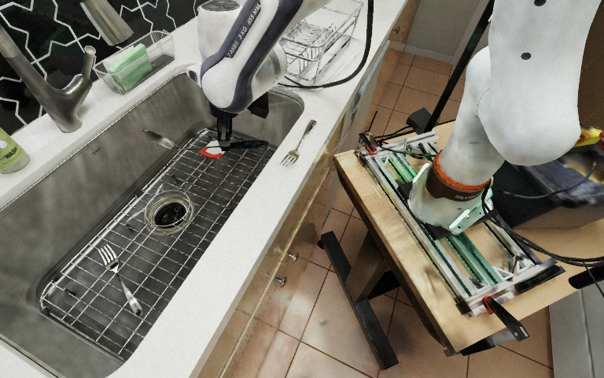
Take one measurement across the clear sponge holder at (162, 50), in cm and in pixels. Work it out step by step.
Actual span ≈ 21.7 cm
Opposite edges: (104, 82), (173, 41)
Span in pixels = √((173 − 104)² + (82 − 41)²) = 80 px
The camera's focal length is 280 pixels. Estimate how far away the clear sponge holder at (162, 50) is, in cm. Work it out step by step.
Depth = focal length × actual span / span in pixels = 280 × 21.7 / 80 = 76.0 cm
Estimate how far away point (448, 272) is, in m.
0.66
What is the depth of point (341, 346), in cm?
121.9
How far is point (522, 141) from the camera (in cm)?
40.9
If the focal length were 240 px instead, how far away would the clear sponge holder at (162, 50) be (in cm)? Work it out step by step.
Depth = focal length × actual span / span in pixels = 240 × 21.7 / 80 = 65.1 cm
